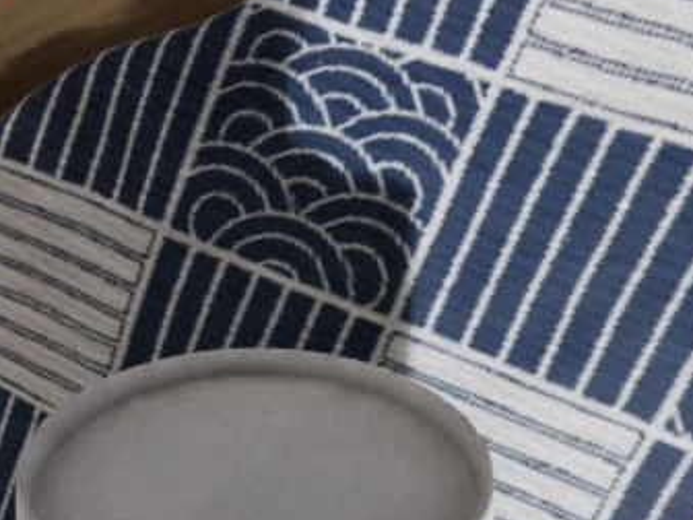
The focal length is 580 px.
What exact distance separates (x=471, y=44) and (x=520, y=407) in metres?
0.10

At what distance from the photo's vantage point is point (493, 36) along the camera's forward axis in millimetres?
169

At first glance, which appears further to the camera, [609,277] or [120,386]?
[609,277]

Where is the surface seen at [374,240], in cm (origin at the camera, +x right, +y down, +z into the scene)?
(0.7, -0.5, 17.5)

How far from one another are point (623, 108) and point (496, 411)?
89 mm

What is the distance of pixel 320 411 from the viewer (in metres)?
0.09

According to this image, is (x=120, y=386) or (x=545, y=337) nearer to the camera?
(x=120, y=386)

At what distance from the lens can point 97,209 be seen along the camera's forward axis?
0.19 m

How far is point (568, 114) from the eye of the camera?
0.17 meters

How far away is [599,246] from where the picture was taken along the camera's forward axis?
17.0 cm

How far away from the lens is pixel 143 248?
0.18m

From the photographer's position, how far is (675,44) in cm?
16.1

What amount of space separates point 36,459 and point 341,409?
42 millimetres

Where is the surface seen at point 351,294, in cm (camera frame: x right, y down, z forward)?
(0.1, 1.1, 17.8)

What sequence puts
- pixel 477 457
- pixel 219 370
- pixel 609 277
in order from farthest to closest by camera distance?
pixel 609 277 → pixel 219 370 → pixel 477 457

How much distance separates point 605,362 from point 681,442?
2.9cm

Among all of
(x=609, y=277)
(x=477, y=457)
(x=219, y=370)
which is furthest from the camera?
(x=609, y=277)

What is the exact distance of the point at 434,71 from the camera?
0.569 feet

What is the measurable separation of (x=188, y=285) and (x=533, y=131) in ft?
0.36

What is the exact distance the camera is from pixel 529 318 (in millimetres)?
173

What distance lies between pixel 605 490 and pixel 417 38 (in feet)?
0.45

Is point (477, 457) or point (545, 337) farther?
point (545, 337)

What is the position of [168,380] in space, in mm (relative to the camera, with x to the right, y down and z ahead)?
(-29, 19, 90)
